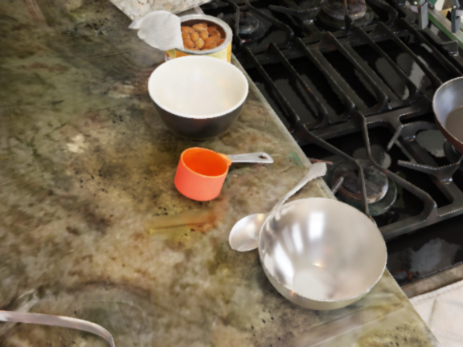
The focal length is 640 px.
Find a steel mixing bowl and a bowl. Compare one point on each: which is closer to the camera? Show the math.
Steel mixing bowl: pixel (317, 270), depth ≈ 65.8 cm
Bowl: pixel (186, 97), depth ≈ 79.0 cm
Compare the depths: 65.8 < 79.0
Answer: steel mixing bowl
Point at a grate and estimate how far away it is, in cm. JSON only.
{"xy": [442, 173], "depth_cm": 95.7}
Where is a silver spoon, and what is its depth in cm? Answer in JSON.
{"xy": [247, 230], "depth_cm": 68.1}
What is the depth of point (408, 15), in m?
1.296
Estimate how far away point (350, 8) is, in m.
1.293
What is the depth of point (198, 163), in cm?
72.2
